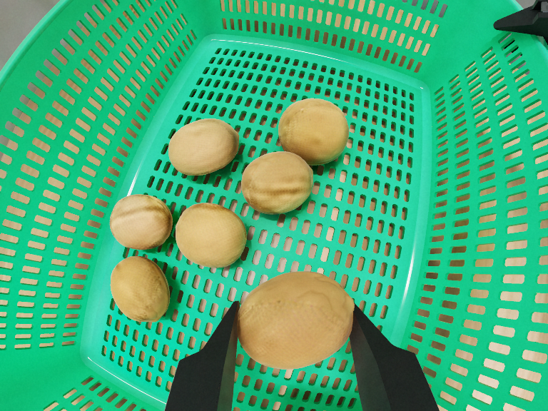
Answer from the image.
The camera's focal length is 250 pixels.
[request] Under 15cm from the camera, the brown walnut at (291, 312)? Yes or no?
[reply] Yes.
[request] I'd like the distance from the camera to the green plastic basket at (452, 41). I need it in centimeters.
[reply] Around 12.1cm.
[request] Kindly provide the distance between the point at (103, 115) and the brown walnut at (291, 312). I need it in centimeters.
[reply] Around 13.8cm.
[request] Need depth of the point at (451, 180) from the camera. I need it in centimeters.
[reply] Around 12.0cm.
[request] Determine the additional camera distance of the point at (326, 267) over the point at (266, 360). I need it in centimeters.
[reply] Around 6.0cm.
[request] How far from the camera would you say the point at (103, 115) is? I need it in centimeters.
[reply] Around 11.5cm.
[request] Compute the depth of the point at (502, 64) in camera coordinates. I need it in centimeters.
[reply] Around 8.4cm.
